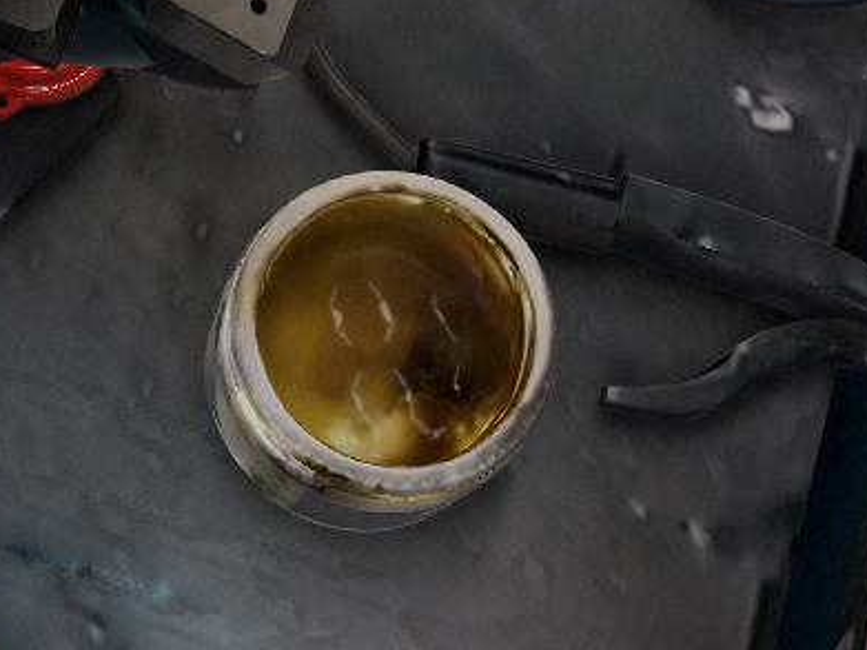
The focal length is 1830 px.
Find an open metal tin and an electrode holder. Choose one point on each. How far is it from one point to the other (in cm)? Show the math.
Open metal tin: at (371, 285), depth ≈ 61.3 cm
Electrode holder: at (548, 216), depth ≈ 63.6 cm
Difference across the image ≈ 6.8 cm
Depth difference = 63.6 - 61.3 = 2.3 cm
Total distance = √(difference across the image² + depth difference²) = √(6.8² + 2.3²) = 7.2 cm
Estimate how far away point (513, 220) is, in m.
0.638
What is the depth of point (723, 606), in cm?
62.5
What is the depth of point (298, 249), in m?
0.599
